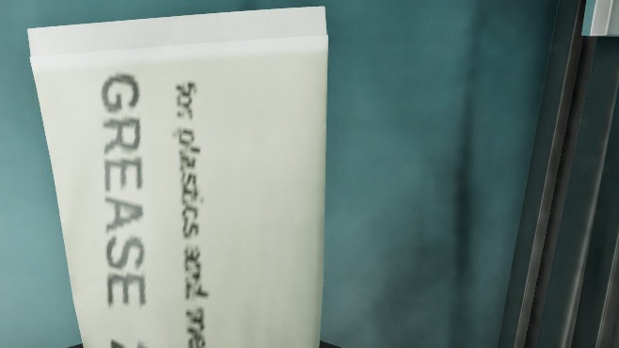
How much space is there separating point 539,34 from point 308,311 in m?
0.06

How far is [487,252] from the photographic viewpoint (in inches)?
4.29

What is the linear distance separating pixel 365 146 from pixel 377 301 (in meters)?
0.03

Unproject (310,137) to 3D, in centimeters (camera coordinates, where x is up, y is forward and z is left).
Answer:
(0.4, 6.1, 0.0)

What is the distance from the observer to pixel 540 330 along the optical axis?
9.8 centimetres

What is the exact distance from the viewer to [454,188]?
0.345 feet

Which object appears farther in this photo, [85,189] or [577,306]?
[577,306]

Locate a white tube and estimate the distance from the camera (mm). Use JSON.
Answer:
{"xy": [144, 182], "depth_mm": 59}

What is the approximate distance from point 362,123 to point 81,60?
5.2cm

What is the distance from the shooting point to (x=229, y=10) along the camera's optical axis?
9.3 centimetres

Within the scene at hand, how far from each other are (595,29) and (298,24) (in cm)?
4.0

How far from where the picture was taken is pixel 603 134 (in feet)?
0.28

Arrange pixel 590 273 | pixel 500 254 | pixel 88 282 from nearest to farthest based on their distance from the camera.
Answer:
1. pixel 88 282
2. pixel 590 273
3. pixel 500 254

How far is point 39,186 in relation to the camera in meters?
0.10

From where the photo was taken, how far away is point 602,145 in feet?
0.28

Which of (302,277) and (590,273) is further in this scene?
(590,273)

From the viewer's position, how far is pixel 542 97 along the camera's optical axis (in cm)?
10.1

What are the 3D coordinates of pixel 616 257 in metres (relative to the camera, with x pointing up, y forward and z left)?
(-0.011, 0.082, -0.040)
